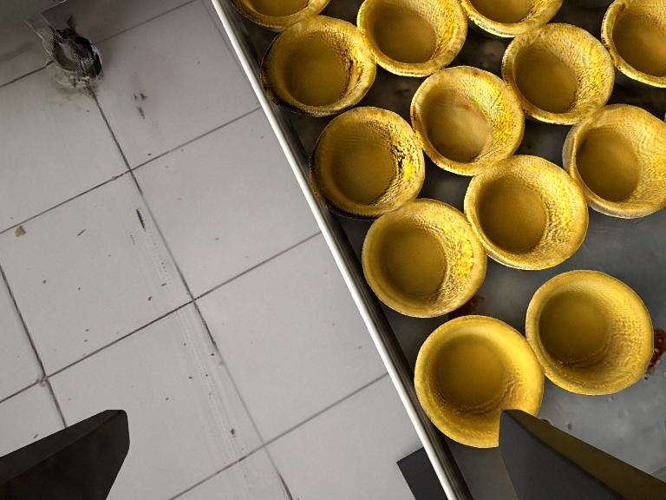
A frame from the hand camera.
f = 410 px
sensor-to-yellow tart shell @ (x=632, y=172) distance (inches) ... 9.4
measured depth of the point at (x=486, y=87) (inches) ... 9.3
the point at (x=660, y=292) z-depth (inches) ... 9.1
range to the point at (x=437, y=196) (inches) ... 9.6
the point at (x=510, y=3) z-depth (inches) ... 10.2
